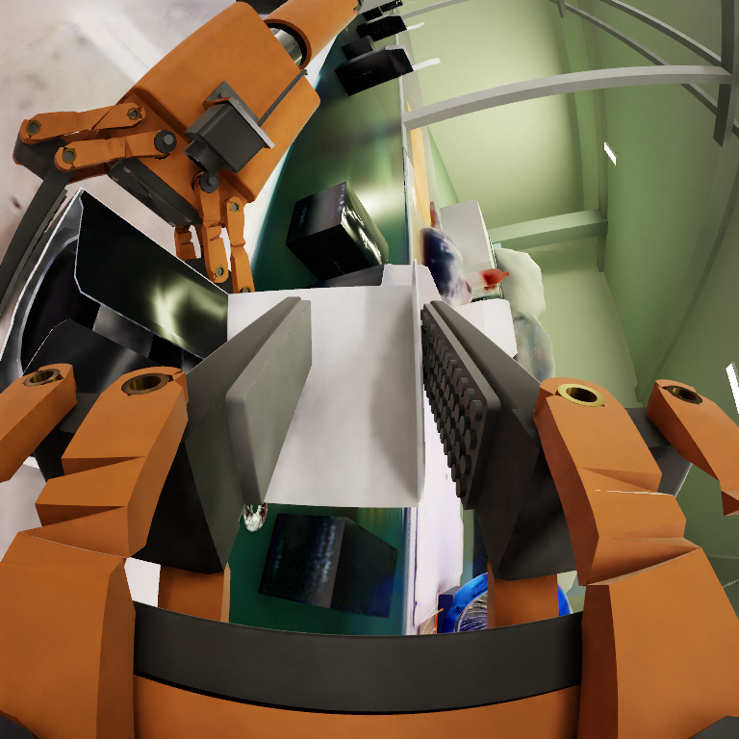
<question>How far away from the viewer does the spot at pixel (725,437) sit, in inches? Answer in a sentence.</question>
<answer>The spot at pixel (725,437) appears at a camera distance of 1.1 inches.</answer>
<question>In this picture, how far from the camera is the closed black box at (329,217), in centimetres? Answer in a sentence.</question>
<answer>The distance from the camera to the closed black box at (329,217) is 35.7 centimetres.</answer>
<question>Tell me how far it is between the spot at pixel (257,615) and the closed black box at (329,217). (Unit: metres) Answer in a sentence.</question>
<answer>The distance from the spot at pixel (257,615) to the closed black box at (329,217) is 0.371 metres.</answer>
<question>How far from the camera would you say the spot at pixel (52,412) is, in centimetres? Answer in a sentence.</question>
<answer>The distance from the camera to the spot at pixel (52,412) is 3.4 centimetres.</answer>
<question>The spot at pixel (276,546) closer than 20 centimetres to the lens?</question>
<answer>No</answer>
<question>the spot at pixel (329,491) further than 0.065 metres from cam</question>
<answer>Yes</answer>
